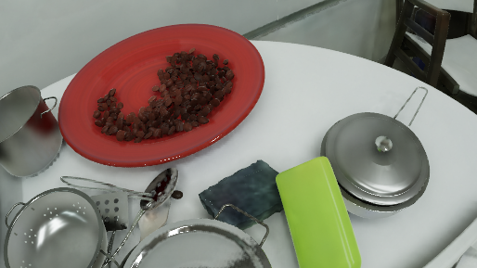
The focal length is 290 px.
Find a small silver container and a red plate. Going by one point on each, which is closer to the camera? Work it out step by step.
Small silver container: at (46, 261), depth ~ 21.4 cm
Red plate: at (137, 70), depth ~ 40.3 cm
Comparison: 21.4 < 40.3
Answer: small silver container
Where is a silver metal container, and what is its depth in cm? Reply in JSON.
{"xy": [32, 127], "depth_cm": 27.1}
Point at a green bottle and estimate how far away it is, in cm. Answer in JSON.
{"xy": [328, 246], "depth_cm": 16.3}
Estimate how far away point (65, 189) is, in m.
0.227
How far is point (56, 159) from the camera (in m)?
0.313
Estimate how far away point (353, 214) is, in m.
0.207
